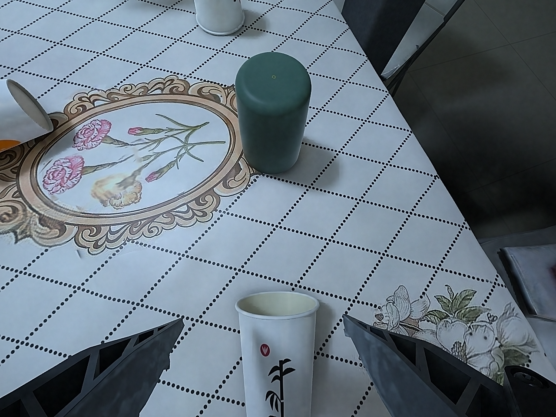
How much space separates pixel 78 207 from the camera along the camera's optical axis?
23.5cm

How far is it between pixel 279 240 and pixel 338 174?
11.1 cm

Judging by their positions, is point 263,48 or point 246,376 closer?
point 246,376

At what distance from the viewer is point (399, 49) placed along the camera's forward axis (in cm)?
70.7

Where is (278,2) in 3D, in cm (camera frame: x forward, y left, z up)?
(33.5, -0.1, 33.4)

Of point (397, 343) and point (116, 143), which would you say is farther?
point (116, 143)

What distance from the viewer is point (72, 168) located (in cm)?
24.6

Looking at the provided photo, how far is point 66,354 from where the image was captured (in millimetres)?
197

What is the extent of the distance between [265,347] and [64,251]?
0.238m

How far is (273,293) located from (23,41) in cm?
48.0

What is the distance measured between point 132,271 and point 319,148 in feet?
0.848

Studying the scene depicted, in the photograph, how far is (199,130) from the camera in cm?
26.7

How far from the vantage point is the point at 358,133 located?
0.279 metres

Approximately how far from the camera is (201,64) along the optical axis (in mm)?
296

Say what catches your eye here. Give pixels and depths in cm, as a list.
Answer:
- white paper cup (266, 363): 15.0 cm
- dark green cup (262, 110): 15.9 cm

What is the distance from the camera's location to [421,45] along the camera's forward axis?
0.722 m

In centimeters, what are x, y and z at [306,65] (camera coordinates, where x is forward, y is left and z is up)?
(30.5, -4.2, 21.1)

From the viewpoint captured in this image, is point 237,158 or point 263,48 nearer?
point 237,158
